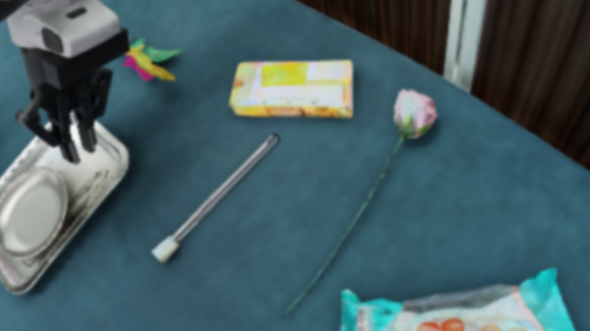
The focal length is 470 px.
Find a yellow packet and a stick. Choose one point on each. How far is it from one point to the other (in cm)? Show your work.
Yellow packet: pixel (262, 82), depth ~ 57.1 cm
Stick: pixel (210, 200), depth ~ 50.5 cm
Gap across the image ~ 14.8 cm
Depth gap = 57.1 - 50.5 = 6.6 cm
Straight-line distance = sqrt(gap across the image**2 + depth gap**2) = sqrt(14.8**2 + 6.6**2) = 16.2 cm
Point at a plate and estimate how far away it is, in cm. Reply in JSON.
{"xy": [40, 206], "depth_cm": 56.0}
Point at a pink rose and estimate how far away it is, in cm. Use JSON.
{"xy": [407, 113], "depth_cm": 48.8}
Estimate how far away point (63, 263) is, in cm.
51.5
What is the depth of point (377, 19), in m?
0.758
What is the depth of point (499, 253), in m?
0.432
